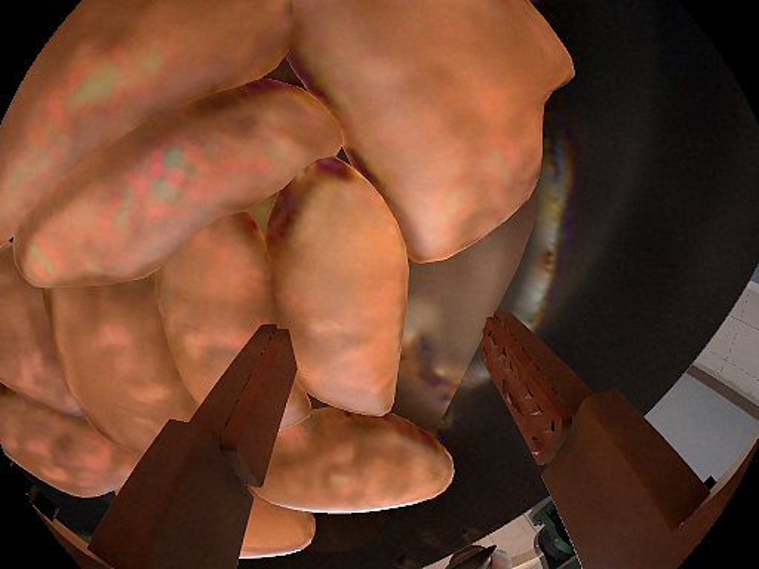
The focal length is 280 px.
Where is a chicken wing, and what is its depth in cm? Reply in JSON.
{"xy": [331, 218], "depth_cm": 5.3}
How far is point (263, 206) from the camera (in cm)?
6.3
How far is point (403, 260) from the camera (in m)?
0.064
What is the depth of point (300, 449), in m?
0.085
